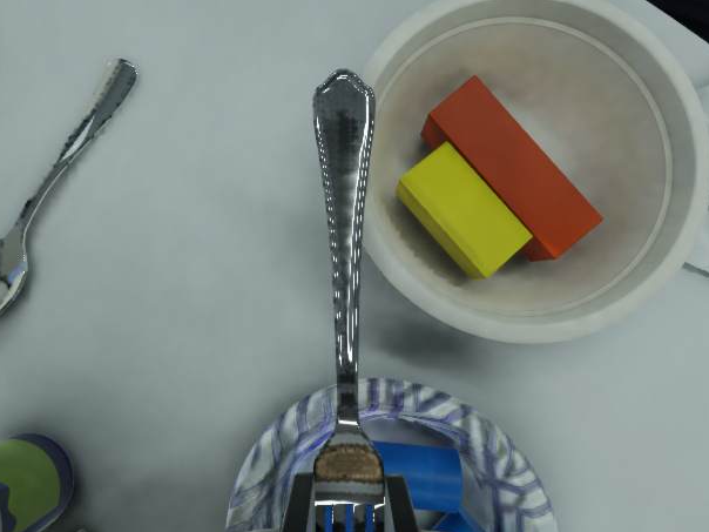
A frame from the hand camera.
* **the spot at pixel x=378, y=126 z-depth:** 19.6 cm
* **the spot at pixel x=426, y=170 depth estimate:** 19.8 cm
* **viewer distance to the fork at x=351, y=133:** 15.0 cm
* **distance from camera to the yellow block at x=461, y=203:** 19.7 cm
